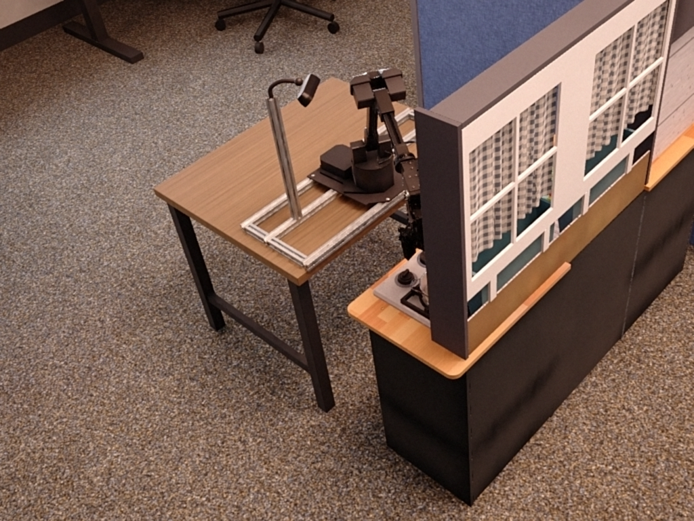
Find the real distance, not the image one, between point (676, 135) and point (570, 342). Measure in centimetres. Roughly is fine. Write numbers in words.

fifty-seven centimetres

Which object has the greater depth, point (546, 45) or point (570, 342)?

point (570, 342)

Checking: how far is point (223, 403) from point (101, 510), in centimetres? Roughly is fine. Write numbers in words.

forty-one centimetres

Between point (205, 314) and point (270, 465), how far is it, in centimetres? Roughly is fine. Write numbers in words.

sixty-one centimetres

